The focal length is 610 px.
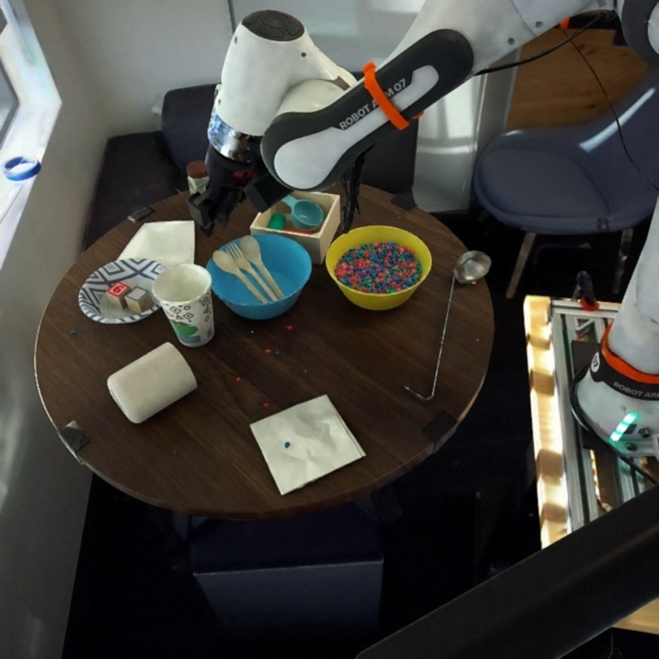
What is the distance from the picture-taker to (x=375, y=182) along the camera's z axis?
233.7cm

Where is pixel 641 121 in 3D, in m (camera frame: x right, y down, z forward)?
(1.169, -0.780, 2.271)

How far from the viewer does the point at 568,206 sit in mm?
2160

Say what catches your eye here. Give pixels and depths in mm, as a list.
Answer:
- chair (552,196): 2199 mm
- yellow bowl (343,244): 1056 mm
- paper cup (190,327): 936 mm
- white mug (160,389): 848 mm
- teal scoop (303,217): 1172 mm
- wooden spoon (250,249): 1055 mm

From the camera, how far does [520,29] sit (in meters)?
0.593

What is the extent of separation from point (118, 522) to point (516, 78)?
219.2 cm

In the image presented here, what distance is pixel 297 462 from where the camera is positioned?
82.5 centimetres

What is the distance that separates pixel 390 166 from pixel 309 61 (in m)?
1.635

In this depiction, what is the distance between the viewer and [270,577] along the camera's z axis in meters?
1.234

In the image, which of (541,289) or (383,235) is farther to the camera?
(541,289)

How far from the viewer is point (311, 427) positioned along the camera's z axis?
33.88 inches

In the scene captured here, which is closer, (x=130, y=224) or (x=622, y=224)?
(x=130, y=224)

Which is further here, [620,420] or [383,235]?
[383,235]

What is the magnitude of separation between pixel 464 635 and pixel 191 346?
2.623 feet

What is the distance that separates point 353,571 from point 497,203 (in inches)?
57.84

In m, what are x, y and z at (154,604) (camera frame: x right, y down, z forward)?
(-0.498, 0.784, 1.726)

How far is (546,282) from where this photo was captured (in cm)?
251.9

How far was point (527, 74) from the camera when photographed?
240.0 cm
